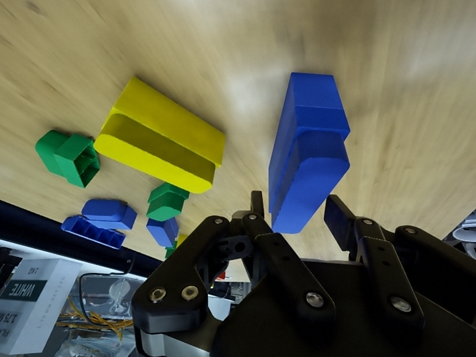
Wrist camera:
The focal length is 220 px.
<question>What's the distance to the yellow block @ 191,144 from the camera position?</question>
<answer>about 0.183 metres</answer>
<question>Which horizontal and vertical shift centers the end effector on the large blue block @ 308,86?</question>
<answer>0.006 metres to the right, 0.085 metres up</answer>
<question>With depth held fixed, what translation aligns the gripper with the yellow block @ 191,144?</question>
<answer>0.082 metres to the left, 0.041 metres up</answer>
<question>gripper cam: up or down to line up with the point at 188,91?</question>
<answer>up</answer>
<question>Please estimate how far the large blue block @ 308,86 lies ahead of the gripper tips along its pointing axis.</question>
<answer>about 0.006 metres</answer>
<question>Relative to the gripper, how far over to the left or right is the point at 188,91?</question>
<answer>0.085 metres to the left</answer>
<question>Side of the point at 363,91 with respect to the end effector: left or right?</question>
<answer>right</answer>
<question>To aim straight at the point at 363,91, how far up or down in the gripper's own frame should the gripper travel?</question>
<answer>0.083 metres up</answer>
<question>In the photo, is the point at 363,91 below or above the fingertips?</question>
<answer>above</answer>
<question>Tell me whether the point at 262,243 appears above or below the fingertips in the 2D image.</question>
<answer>below</answer>
